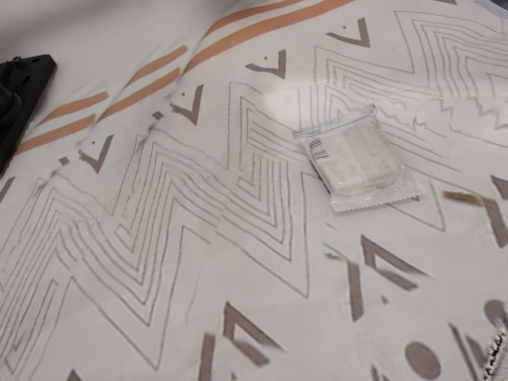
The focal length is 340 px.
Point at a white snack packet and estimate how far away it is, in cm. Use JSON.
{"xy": [339, 145], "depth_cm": 21.5}
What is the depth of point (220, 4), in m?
0.358
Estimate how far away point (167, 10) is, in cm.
39.2
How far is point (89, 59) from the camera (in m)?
0.381
